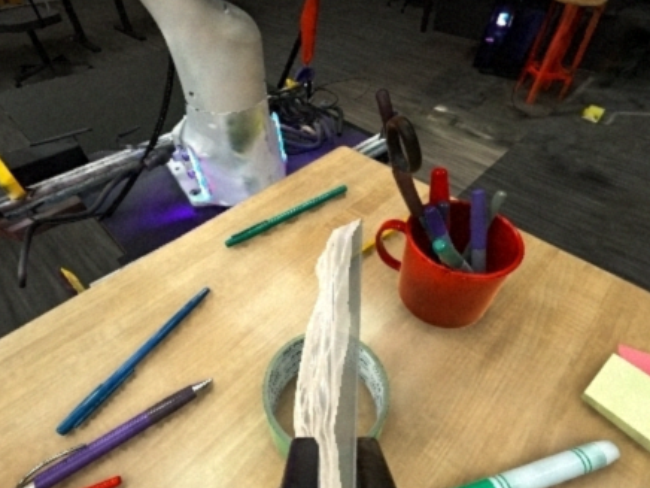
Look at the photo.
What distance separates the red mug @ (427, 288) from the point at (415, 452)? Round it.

As the crow flies, the red mug @ (427, 288) to the point at (415, 452) is 5 in.

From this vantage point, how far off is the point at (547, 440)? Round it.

In this image, the depth of the point at (547, 440) is roughly 10 in.

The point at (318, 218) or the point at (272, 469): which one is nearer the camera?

Comparing how far the point at (318, 218) and the point at (272, 469) are from the camera, the nearer is the point at (272, 469).

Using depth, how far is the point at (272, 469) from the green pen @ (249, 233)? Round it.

The point at (272, 469) and the green pen @ (249, 233) are 9 in apart.

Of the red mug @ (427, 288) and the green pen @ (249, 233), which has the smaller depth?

Of the red mug @ (427, 288) and the green pen @ (249, 233), the lower depth value goes to the red mug.

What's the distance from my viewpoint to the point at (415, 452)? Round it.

From the viewpoint of this photo, the point at (415, 452) is 9 in away.

